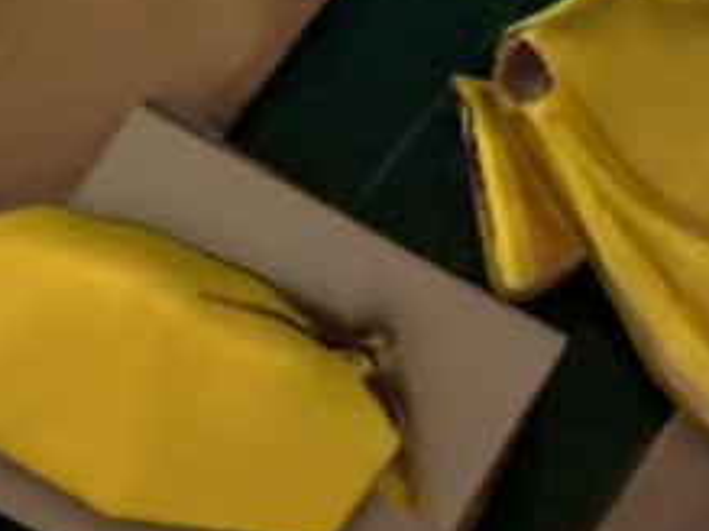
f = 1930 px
The estimated depth of the point at column 144, row 403 from the camera is 71.8 centimetres.
The real-world distance between the point at column 4, row 1 and the point at column 471, row 8 is approximately 20.4 centimetres.
Looking at the point at column 66, row 416 and the point at column 526, row 30, what sits nearer the lens is the point at column 66, row 416.
From the lens, the point at column 4, row 1 is about 83.8 centimetres away.
